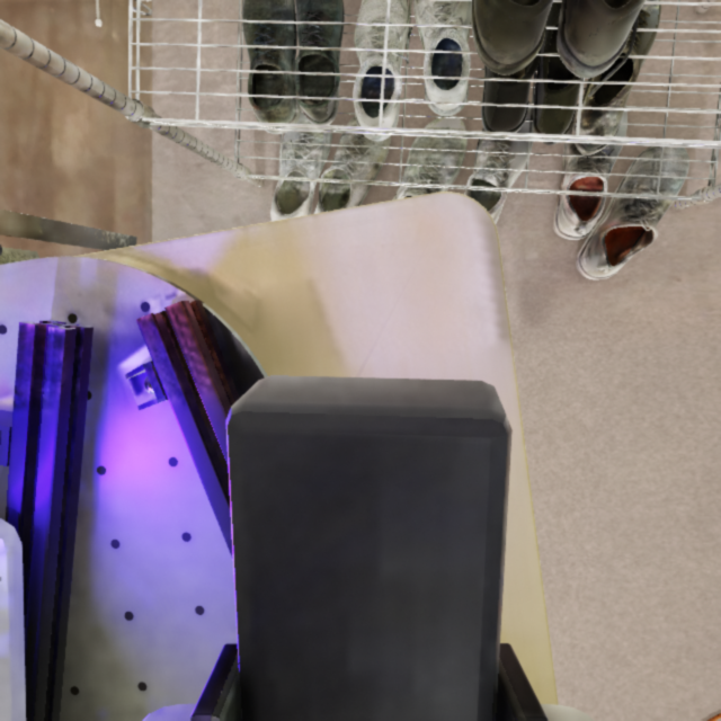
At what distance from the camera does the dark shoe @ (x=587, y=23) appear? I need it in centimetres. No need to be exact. 65 centimetres
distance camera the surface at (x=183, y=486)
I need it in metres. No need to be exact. 0.32 metres
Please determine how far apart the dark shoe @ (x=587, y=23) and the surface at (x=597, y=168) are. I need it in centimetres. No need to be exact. 58 centimetres
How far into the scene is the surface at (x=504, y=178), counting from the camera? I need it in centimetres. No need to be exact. 123 centimetres
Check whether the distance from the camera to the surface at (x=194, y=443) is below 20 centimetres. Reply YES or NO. NO
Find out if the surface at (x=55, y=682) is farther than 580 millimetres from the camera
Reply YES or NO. NO
